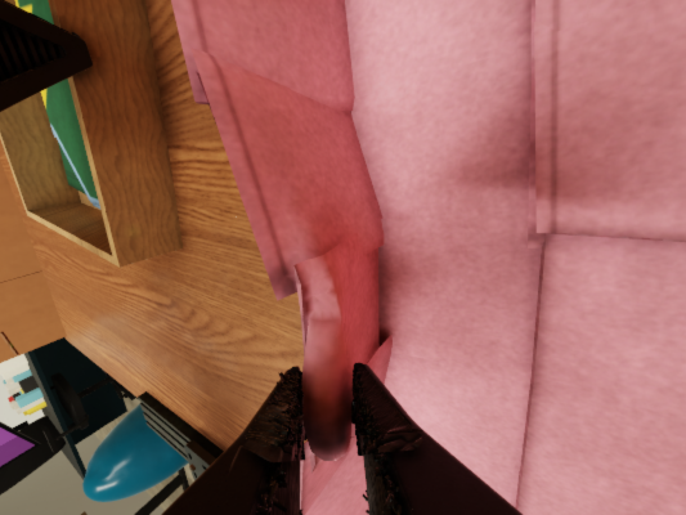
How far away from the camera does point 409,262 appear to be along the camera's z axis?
16.0cm

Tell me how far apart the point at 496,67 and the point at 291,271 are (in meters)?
0.111

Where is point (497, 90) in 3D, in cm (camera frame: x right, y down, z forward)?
(6.0, -6.5, 12.4)

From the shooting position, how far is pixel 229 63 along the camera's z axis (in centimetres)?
10.1

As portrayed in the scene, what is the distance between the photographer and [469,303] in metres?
0.154

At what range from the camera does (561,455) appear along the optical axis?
15.1 cm

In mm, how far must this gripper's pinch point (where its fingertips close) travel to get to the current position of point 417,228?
88

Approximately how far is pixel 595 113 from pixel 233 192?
0.686 feet

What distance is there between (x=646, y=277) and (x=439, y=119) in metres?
0.097

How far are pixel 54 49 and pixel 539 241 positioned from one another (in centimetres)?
28.8

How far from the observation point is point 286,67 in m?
0.120

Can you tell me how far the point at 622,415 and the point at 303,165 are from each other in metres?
0.165

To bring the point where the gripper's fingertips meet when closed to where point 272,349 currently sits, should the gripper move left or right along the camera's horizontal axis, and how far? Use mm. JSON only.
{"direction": "left", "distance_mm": 58}

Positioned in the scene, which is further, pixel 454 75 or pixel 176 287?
pixel 176 287

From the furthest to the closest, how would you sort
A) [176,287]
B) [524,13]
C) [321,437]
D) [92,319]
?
[92,319], [176,287], [524,13], [321,437]

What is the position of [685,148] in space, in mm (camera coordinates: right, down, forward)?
(103, -33, 97)

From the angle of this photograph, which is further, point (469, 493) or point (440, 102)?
point (440, 102)

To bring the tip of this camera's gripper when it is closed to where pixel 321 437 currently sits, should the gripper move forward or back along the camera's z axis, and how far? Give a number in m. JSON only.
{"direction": "back", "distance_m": 0.018}

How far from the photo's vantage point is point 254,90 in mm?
106

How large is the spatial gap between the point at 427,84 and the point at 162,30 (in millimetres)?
207

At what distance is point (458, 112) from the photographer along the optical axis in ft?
0.435

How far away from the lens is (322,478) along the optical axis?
163 millimetres

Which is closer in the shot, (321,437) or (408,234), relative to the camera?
(321,437)

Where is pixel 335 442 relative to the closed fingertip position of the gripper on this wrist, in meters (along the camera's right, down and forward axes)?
(0.003, 0.009, -0.017)

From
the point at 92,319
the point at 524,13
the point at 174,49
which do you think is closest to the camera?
the point at 524,13

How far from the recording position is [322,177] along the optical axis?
0.420ft

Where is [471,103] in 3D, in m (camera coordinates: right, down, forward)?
(0.052, -0.063, 0.129)
